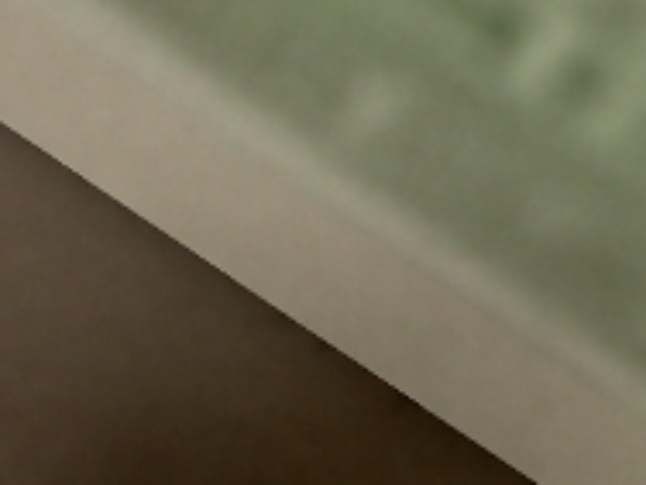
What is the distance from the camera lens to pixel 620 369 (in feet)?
0.287

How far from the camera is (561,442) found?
0.087 meters

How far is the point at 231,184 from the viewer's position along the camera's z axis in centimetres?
8.6

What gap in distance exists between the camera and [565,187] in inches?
3.47

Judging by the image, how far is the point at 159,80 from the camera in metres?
0.086

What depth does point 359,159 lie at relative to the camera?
8.7 centimetres

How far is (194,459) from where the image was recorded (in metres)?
0.086
